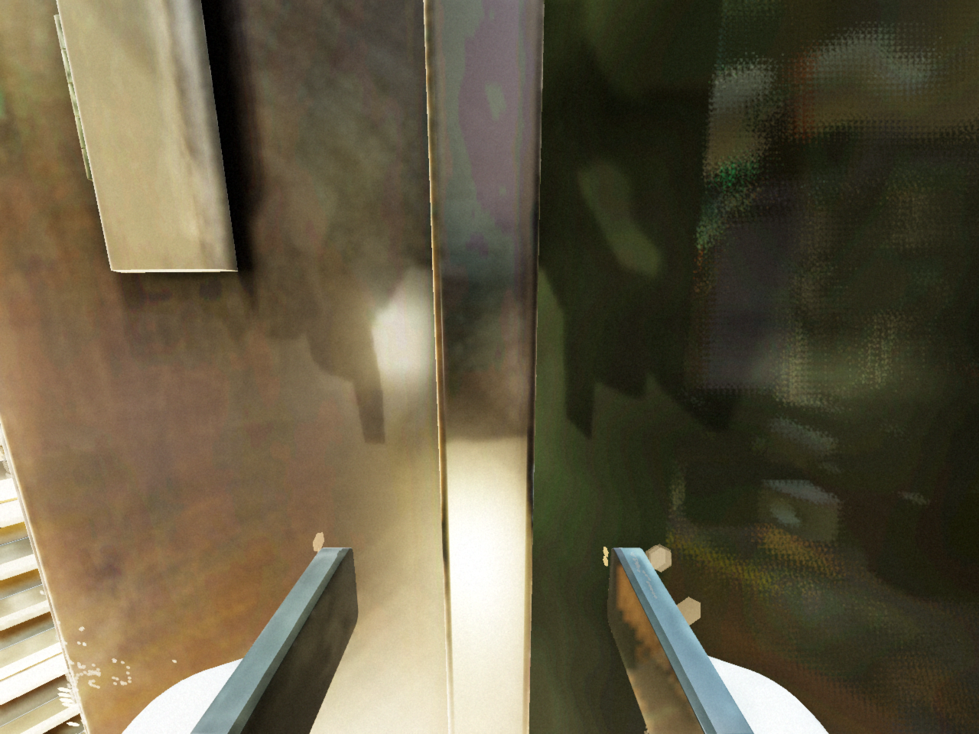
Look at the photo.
The surface at (141, 472): how far in front of the fingers, along the direction the hand points?

About 3.2 centimetres.

Hey, is the surface at (30, 79) within 9.3 centimetres of your fingertips right now? Answer yes or no.

No.

Which vertical way does the arm shift, in its camera's picture, to aim straight at the surface at (11, 690)?

Down.

To point the jaws dead-on at the surface at (141, 472), how much should they move horizontally and vertically in the gripper's frame?

12.3 centimetres to the left and 1.0 centimetres up.

Along the approach direction, how far is the surface at (11, 690) past the fingertips?

About 6.1 centimetres.

What lateral offset do the fingertips have to make up to be aligned with the surface at (11, 690)?

24.8 centimetres to the left.

